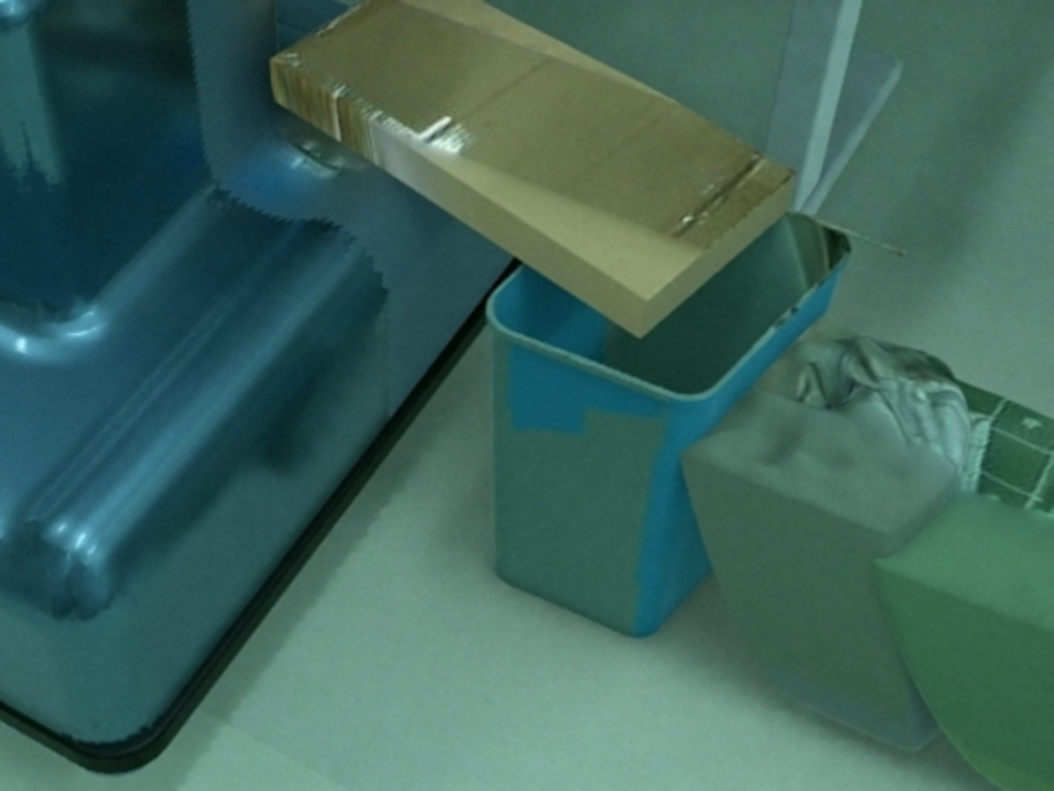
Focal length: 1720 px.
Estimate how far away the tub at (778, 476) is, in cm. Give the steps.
True size ~ 37.2 cm
Edge pixels: (492, 445), (954, 490)
Size in pixels = sqrt((954 - 492)**2 + (490 - 445)**2) = 464 px
Distance from the camera = focal length * true size / size in pixels = 1720 * 37.2 / 464 = 137.9 cm
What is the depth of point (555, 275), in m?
1.360
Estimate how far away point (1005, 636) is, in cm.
129.2
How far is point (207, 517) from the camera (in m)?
1.291
